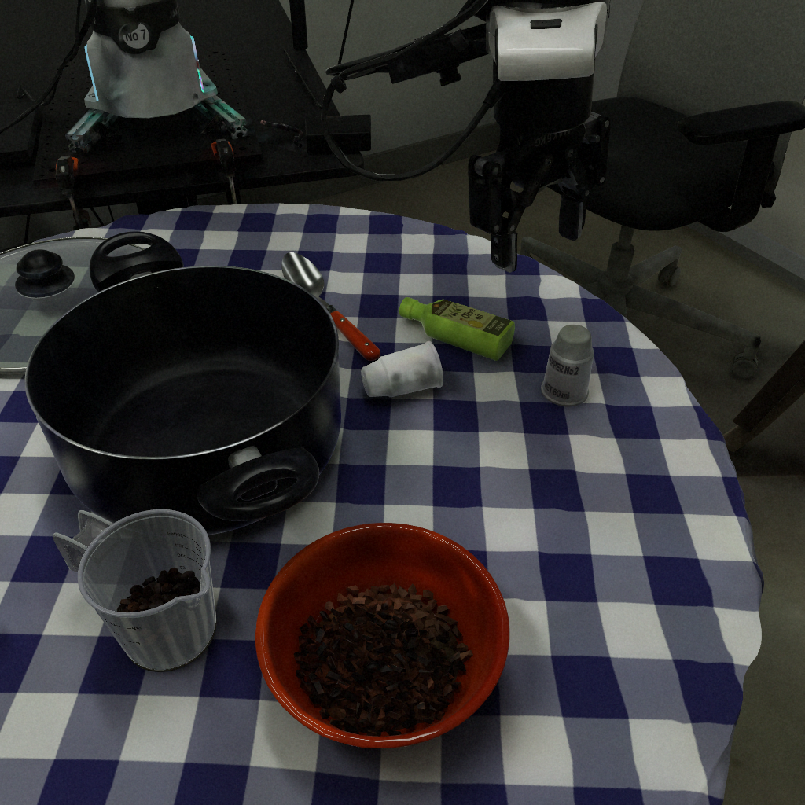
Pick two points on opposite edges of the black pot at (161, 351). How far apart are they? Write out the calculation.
Physical size ≈ 26.0 cm
Endpoints: (35, 345), (335, 446)
Apparent size = √((335 - 35)² + (446 - 345)²) = 317 px
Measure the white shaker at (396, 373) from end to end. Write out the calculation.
Physical size ≈ 7.4 cm
Endpoints: (363, 382), (440, 362)
Apparent size = √((440 - 363)² + (382 - 362)²) = 80 px
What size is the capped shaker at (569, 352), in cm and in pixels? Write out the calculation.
Physical size ≈ 7.8 cm
Endpoints: (562, 406), (573, 324)
Apparent size = √((573 - 562)² + (406 - 324)²) = 83 px
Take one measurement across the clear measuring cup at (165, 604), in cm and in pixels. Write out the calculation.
Physical size ≈ 11.0 cm
Endpoints: (121, 519), (194, 660)
Apparent size = √((194 - 121)² + (660 - 519)²) = 159 px
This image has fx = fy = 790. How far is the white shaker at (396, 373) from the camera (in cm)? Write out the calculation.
Distance from the camera = focal length · physical size / apparent size = 790 · 7.4 / 80 = 73.1 cm
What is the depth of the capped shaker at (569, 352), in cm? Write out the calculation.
Distance from the camera = focal length · physical size / apparent size = 790 · 7.8 / 83 = 74.2 cm
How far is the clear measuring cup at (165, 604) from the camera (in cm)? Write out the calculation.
Distance from the camera = focal length · physical size / apparent size = 790 · 11.0 / 159 = 54.7 cm
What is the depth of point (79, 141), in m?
1.073
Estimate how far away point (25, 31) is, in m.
1.506
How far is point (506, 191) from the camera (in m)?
0.637
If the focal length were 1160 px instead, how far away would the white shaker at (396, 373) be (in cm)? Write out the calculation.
Distance from the camera = focal length · physical size / apparent size = 1160 · 7.4 / 80 = 107.3 cm
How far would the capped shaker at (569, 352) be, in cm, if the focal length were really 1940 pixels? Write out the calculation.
Distance from the camera = focal length · physical size / apparent size = 1940 · 7.8 / 83 = 182.3 cm
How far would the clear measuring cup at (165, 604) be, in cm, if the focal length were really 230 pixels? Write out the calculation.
Distance from the camera = focal length · physical size / apparent size = 230 · 11.0 / 159 = 15.9 cm
